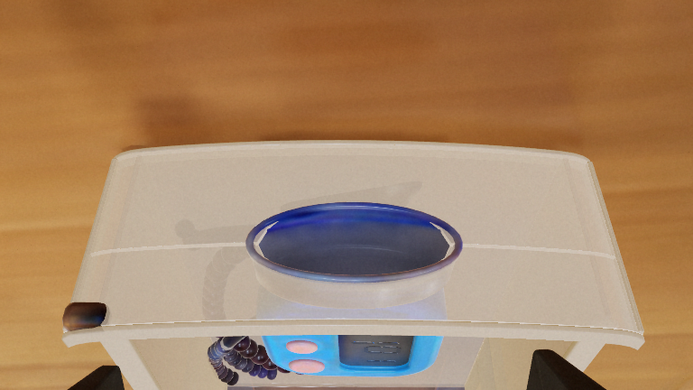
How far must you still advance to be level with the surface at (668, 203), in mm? 93
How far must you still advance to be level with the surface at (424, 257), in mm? 56
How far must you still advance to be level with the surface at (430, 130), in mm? 79
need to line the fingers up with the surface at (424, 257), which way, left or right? right
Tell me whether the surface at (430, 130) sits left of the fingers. No.
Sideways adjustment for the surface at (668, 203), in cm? 10.5 to the right
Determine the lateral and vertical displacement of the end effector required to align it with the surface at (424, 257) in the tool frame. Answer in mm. 24 to the right, then 11 down
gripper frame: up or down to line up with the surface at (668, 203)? down
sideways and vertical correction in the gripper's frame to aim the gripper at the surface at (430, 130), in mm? 27 to the right, then 15 up
